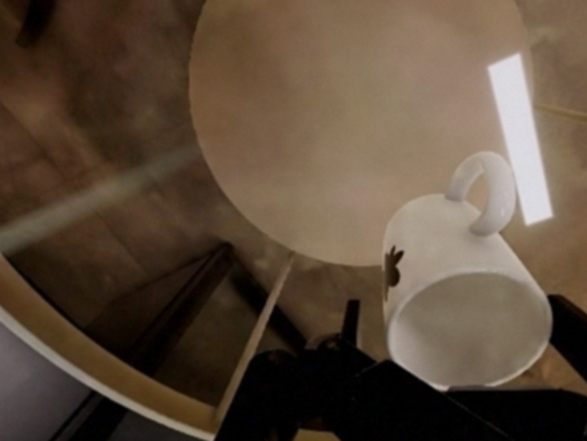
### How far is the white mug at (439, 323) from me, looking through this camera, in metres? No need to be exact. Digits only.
0.17

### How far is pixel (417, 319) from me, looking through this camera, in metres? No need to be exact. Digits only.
0.17

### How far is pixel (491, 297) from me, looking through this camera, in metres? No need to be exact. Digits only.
0.16

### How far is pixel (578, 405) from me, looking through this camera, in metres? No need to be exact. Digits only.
0.06

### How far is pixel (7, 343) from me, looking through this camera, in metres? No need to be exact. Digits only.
0.89

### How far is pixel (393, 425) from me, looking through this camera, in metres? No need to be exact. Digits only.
0.09

